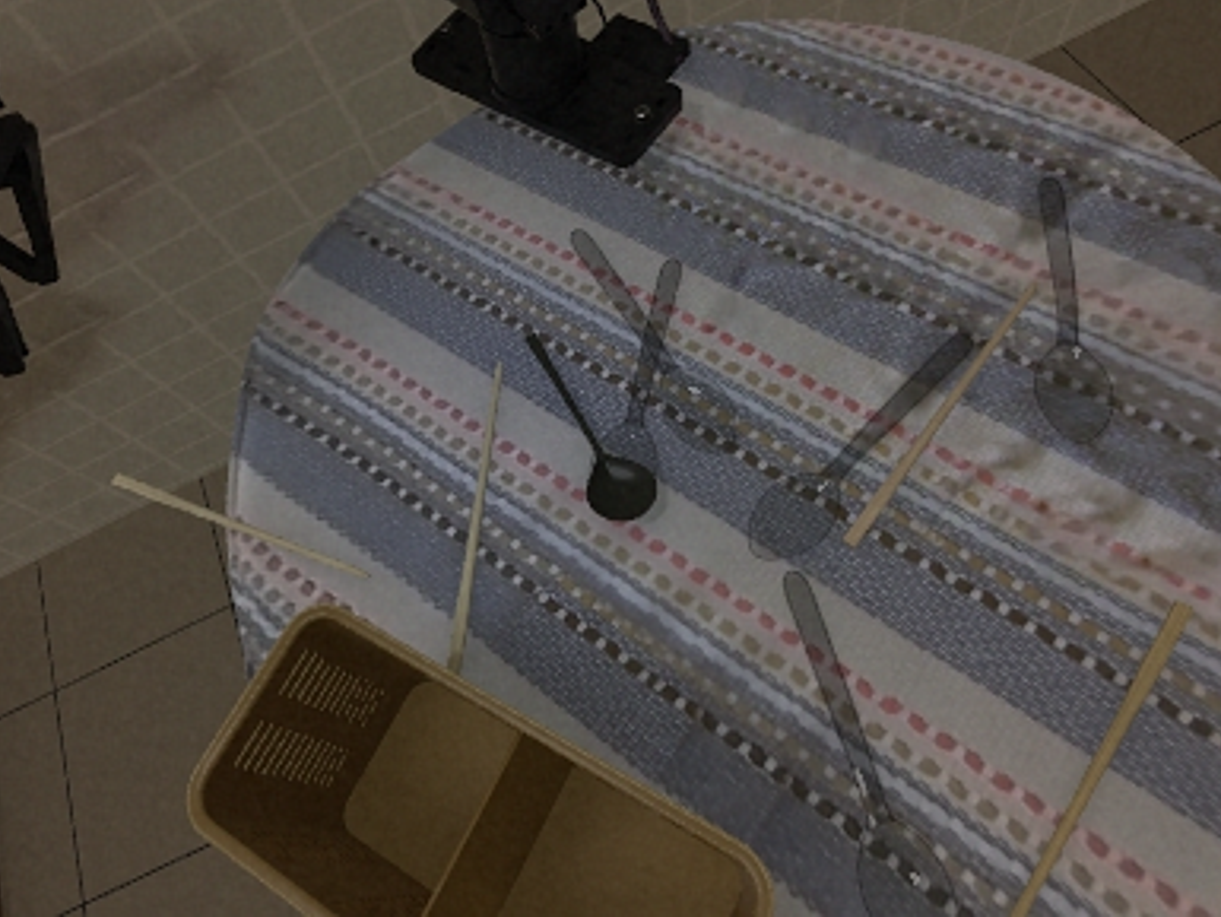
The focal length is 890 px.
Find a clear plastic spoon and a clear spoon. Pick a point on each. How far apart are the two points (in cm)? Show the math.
Clear plastic spoon: at (784, 512), depth ≈ 48.0 cm
Clear spoon: at (1073, 376), depth ≈ 48.1 cm
Gap in the image plane ≈ 17.3 cm
Depth gap = 48.1 − 48.0 = 0.1 cm
Total distance = √(gap in the image plane² + depth gap²) = √(17.3² + 0.1²) = 17.3 cm
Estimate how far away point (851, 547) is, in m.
0.465
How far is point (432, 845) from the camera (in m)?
0.437
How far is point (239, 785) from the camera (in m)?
0.353
